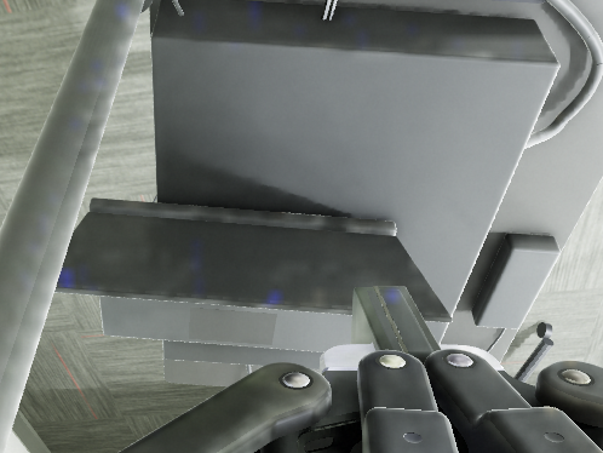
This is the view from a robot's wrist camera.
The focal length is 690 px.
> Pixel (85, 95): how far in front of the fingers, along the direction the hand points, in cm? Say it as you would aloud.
twenty-five centimetres
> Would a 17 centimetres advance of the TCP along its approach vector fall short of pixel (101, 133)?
yes
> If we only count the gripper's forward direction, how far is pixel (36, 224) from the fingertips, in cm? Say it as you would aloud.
fifteen centimetres
